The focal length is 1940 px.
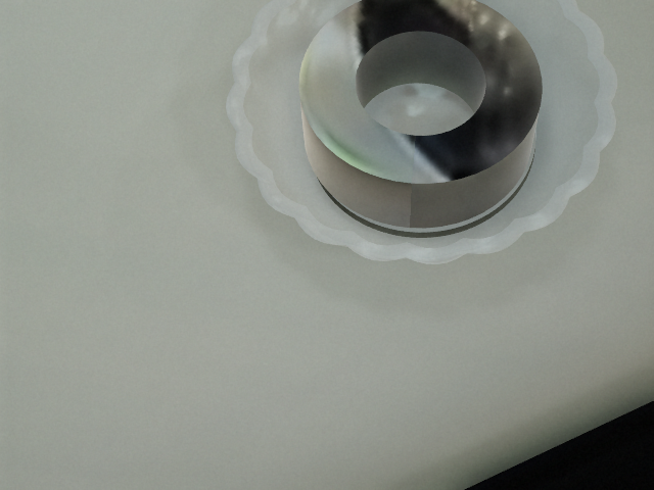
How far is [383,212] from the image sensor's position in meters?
0.425

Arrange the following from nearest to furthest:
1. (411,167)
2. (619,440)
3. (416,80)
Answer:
(619,440), (411,167), (416,80)

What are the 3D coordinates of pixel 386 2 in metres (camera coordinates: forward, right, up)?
(0.438, 0.013, 0.055)

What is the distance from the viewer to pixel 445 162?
0.414m

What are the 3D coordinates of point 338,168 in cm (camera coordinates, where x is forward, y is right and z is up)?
(42.0, 0.3, 1.6)

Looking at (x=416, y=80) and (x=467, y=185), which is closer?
(x=467, y=185)

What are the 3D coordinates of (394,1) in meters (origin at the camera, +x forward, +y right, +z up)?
(0.438, 0.015, 0.055)

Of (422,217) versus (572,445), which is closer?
(572,445)

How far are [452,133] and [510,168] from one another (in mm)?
15

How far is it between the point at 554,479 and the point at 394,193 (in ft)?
0.238

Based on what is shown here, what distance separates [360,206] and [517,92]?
1.67 inches

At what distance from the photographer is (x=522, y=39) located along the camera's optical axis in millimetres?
432

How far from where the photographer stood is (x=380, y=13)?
1.431 ft

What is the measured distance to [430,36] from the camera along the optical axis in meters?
0.434

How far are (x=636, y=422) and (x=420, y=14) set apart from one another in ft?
0.349

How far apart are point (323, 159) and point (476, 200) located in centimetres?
3.5

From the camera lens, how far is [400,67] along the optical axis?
0.443m

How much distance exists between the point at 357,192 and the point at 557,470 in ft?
0.255

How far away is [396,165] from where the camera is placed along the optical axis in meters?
0.414

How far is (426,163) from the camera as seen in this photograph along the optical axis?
0.414 m

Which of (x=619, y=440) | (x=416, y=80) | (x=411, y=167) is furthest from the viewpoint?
(x=416, y=80)

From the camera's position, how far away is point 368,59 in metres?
0.433

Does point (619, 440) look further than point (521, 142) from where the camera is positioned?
No
